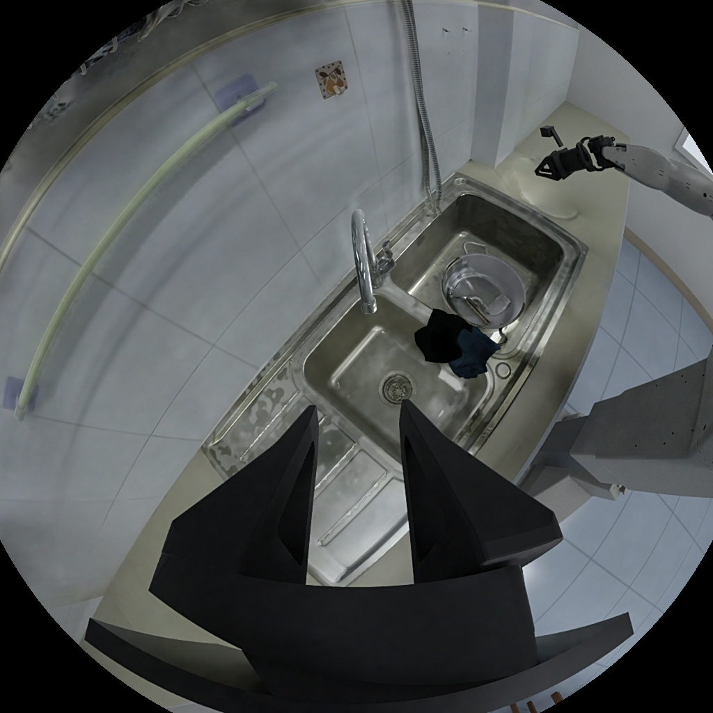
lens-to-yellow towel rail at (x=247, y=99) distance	8.1 inches.
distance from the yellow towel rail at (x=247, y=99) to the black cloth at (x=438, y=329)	21.9 inches.
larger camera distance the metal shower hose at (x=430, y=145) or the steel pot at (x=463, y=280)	The steel pot.
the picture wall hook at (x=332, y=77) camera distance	10.7 inches.
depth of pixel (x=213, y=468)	23.8 inches.
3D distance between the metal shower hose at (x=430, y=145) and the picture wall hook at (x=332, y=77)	10.9 inches.
